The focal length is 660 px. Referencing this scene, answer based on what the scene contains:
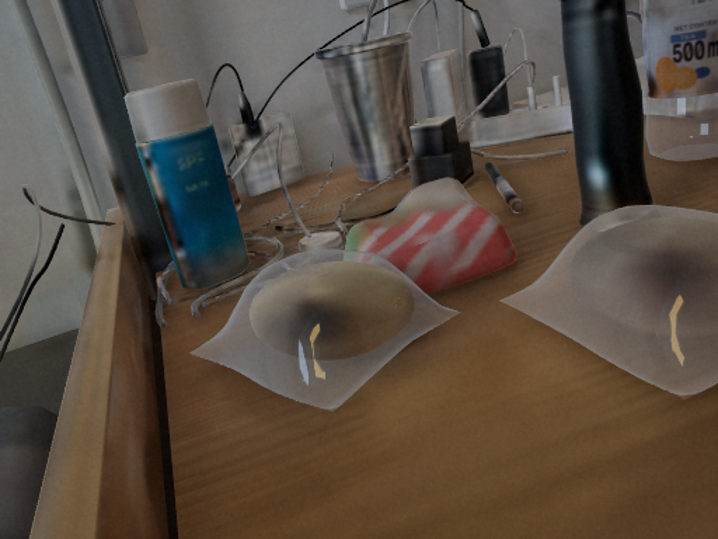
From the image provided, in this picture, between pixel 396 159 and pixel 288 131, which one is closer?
pixel 396 159

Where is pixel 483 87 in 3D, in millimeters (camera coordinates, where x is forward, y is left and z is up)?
(628, -119, 174)

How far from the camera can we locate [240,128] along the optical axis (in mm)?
618

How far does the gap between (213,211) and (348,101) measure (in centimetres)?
20.8

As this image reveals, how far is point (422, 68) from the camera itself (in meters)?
0.580

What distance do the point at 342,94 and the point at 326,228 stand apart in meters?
0.145

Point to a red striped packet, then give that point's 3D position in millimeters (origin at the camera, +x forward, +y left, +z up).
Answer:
[432,223], at (358, -40, 25)

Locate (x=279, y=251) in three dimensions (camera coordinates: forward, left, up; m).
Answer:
(0.429, 0.052, 0.011)

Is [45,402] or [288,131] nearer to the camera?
[45,402]

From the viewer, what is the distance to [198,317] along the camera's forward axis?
14.49 inches

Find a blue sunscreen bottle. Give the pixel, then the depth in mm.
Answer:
[191, 228], 399 mm

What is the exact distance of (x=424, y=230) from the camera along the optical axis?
13.91 inches

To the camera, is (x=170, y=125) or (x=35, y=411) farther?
(x=170, y=125)

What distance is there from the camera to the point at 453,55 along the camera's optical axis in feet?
1.965

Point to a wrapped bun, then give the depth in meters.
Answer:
(320, 309), 0.257 meters

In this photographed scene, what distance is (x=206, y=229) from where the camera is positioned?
404 mm

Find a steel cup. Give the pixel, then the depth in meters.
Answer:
[376, 135], 0.570 meters

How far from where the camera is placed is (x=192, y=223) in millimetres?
398

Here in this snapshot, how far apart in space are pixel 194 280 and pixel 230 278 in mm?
24

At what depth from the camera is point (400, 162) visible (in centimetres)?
58.4

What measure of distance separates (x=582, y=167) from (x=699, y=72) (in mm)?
137
